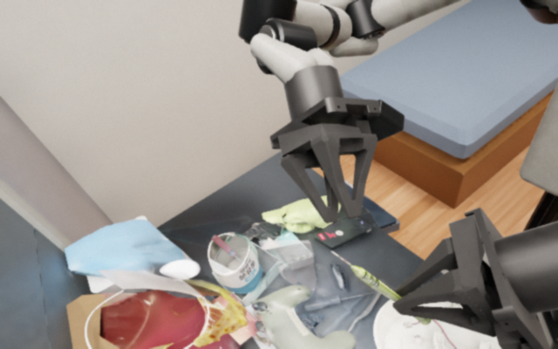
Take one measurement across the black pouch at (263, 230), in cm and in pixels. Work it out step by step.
Real size: about 8.8 cm
Opposite edges: (247, 230), (281, 230)
Apparent size = 281 - 247 = 34 px
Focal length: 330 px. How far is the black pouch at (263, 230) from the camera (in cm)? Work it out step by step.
Depth = focal length * real size / apparent size = 330 * 8.8 / 34 = 85.4 cm
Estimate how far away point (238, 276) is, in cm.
65.2
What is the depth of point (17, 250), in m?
0.612
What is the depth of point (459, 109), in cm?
154.1
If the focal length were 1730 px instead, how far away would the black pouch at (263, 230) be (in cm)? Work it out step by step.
Depth = focal length * real size / apparent size = 1730 * 8.8 / 34 = 447.8 cm
